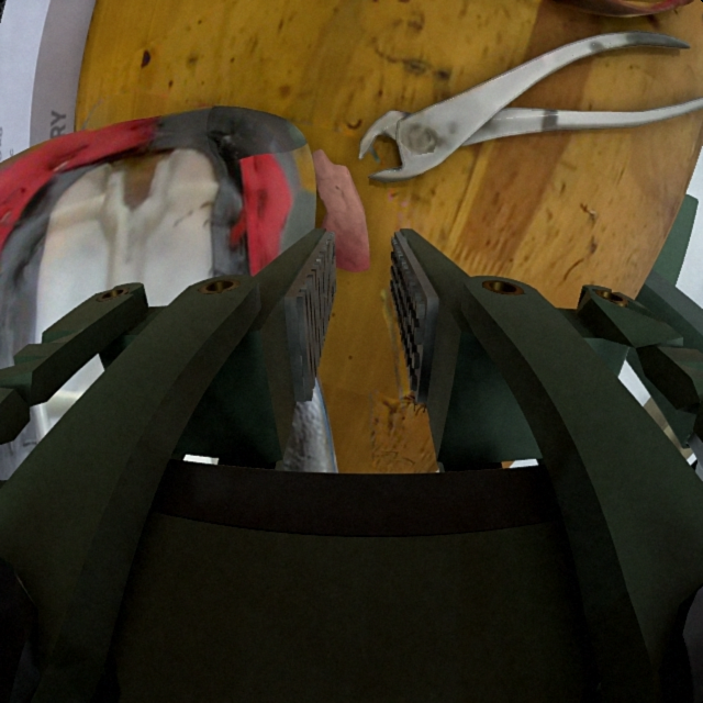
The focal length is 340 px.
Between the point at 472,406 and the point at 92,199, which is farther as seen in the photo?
the point at 92,199

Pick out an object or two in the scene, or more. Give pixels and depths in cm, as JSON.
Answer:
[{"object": "silver pliers", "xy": [471, 109], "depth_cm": 10.5}]

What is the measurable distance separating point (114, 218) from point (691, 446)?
2.083 ft

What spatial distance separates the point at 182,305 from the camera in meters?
0.038

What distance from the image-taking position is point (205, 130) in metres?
0.121

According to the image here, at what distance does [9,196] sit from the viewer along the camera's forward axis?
0.205 ft

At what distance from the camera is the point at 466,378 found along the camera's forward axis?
0.144ft

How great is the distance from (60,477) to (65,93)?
9.10 inches

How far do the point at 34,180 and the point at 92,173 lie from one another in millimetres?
26

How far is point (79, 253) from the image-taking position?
0.102 m

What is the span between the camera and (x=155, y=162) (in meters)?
0.111

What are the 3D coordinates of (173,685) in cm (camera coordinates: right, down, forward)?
(-0.9, 1.6, 0.9)

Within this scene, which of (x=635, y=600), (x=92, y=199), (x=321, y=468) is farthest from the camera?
(x=321, y=468)

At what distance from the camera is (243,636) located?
0.040ft

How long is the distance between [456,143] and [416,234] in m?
0.053

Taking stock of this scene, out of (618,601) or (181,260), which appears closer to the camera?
(618,601)

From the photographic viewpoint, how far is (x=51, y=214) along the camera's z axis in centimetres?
8.5

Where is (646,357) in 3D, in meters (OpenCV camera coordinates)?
(0.035, 0.001, 0.030)
